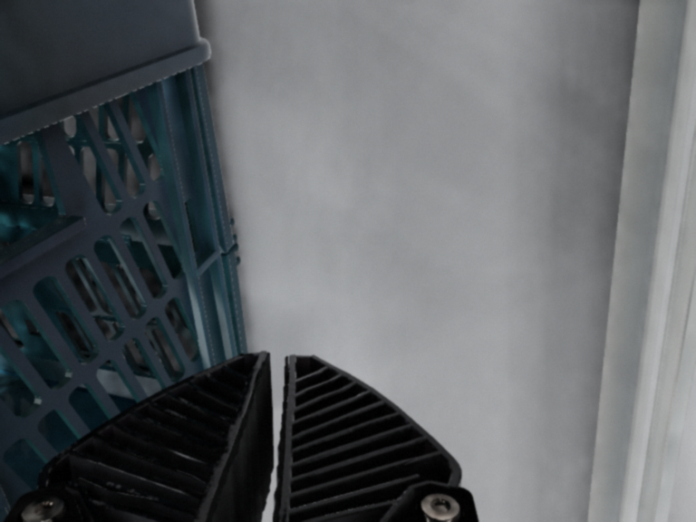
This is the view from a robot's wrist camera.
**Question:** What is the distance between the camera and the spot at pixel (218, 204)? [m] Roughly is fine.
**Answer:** 0.19 m.

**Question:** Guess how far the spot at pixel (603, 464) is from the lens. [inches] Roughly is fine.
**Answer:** 7 in.

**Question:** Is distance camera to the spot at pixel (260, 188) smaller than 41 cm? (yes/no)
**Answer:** Yes.

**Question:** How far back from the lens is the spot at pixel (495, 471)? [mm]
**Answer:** 207 mm.

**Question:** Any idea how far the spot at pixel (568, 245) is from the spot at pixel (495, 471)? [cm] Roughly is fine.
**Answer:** 8 cm.

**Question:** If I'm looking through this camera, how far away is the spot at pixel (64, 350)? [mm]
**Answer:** 138 mm.

